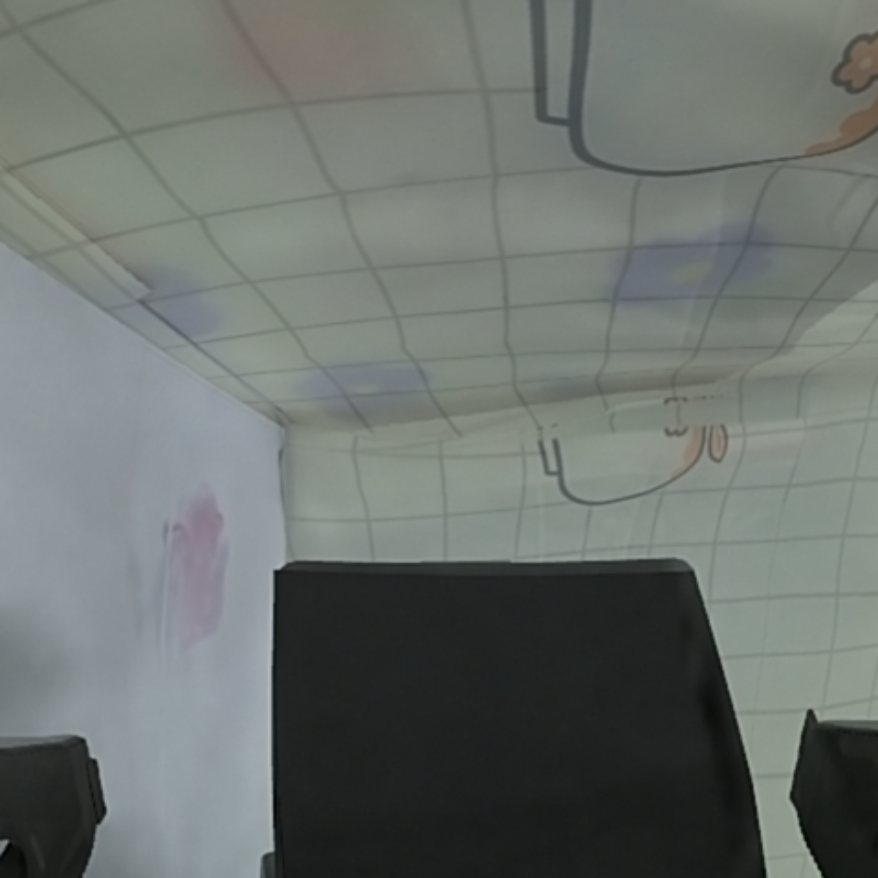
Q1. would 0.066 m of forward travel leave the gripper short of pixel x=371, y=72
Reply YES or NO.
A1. YES

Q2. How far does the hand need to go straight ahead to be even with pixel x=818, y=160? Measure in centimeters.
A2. 18.9 cm along the approach axis.

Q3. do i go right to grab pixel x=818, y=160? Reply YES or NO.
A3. YES

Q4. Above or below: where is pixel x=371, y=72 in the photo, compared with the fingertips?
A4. In the photo, pixel x=371, y=72 is above the fingertips.

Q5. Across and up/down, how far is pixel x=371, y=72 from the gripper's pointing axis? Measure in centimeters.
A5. Shift 2.7 cm to the left and 16.5 cm up.

